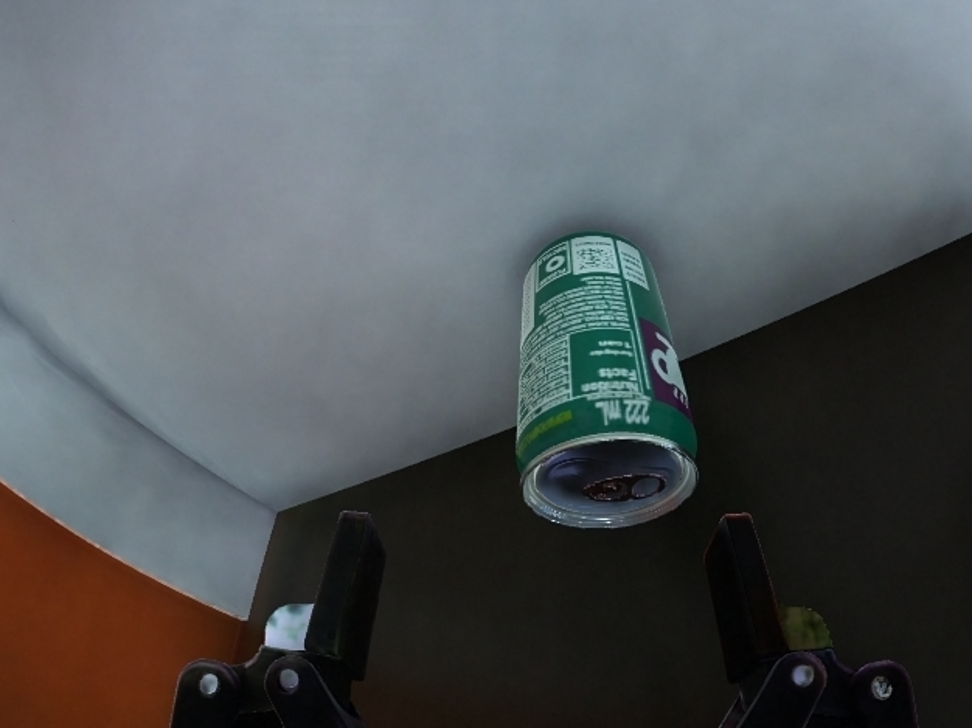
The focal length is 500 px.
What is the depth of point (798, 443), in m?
0.19
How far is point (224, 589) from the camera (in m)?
0.32
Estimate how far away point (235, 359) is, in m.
0.26
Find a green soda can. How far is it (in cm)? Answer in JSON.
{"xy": [587, 286], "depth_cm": 16.8}
